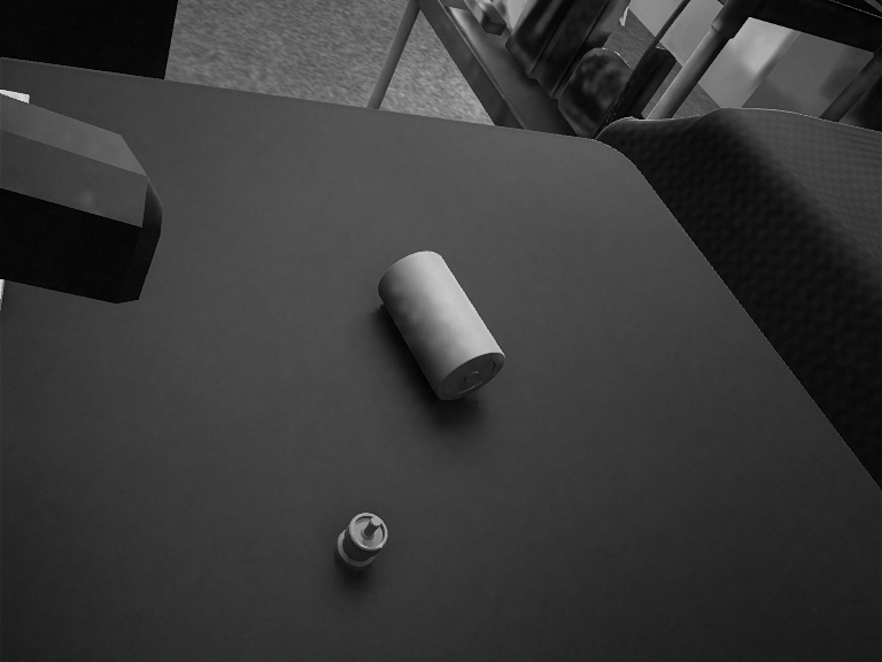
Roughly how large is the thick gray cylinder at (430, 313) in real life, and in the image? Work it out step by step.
True size ≈ 6.5 cm
Endpoints: (397, 260), (478, 388)
Apparent size = √((478 − 397)² + (388 − 260)²) = 151 px
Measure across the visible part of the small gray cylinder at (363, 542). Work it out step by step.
True size ≈ 1.3 cm
Endpoints: (345, 529), (377, 553)
Apparent size = √((377 − 345)² + (553 − 529)²) = 40 px
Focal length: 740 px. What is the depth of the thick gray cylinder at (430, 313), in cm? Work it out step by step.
Distance = focal length × true size ÷ apparent size = 740 × 6.5 ÷ 151 = 31.9 cm
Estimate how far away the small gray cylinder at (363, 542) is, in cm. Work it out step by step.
Distance = focal length × true size ÷ apparent size = 740 × 1.3 ÷ 40 = 24.1 cm
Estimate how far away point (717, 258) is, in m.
0.717
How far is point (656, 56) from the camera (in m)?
1.110
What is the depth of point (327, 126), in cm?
41.4
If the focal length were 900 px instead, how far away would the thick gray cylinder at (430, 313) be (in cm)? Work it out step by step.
Distance = focal length × true size ÷ apparent size = 900 × 6.5 ÷ 151 = 38.7 cm
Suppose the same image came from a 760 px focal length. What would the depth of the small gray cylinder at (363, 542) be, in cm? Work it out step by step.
Distance = focal length × true size ÷ apparent size = 760 × 1.3 ÷ 40 = 24.7 cm
